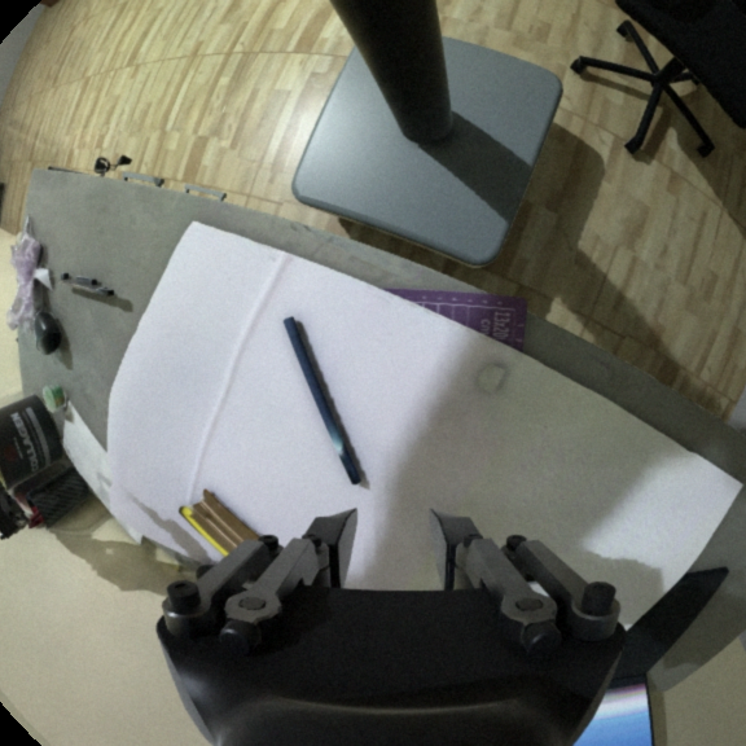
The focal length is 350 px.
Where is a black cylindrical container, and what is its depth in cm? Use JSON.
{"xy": [62, 496], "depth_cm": 36.0}
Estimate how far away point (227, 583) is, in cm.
6.1
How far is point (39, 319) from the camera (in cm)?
30.1
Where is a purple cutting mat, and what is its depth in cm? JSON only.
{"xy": [490, 307], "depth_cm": 22.9}
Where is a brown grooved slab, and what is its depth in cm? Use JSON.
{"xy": [207, 517], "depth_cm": 33.2}
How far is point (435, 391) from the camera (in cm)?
25.0
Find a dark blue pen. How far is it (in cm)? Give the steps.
Location: (302, 354)
Edge pixels: (287, 318), (356, 484)
Size in pixels = √((356 − 287)² + (484 − 318)²) = 180 px
True size ≈ 13.9 cm
Distance from the camera = focal length × true size / size in pixels = 350 × 13.9 / 180 = 27.0 cm
